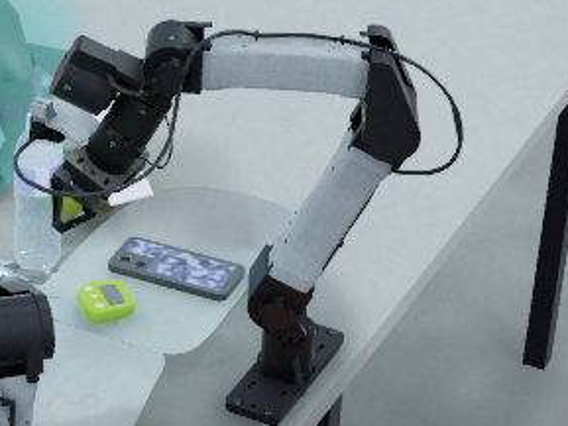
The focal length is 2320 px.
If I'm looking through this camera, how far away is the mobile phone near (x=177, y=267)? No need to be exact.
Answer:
That's 2.9m.
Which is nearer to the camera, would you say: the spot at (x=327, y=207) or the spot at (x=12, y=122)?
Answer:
The spot at (x=327, y=207) is closest.
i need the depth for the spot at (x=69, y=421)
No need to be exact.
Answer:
Roughly 2.6m.
